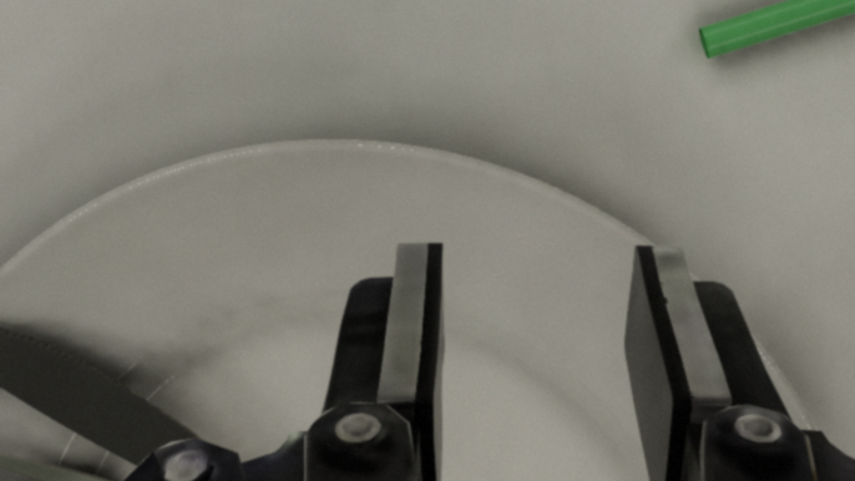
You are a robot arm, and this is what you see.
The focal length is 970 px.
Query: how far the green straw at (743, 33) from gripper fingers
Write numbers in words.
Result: one hundred eleven millimetres
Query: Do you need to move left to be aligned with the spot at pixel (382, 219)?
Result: yes
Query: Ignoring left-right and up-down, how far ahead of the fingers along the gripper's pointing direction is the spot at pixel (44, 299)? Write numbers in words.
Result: seventy millimetres
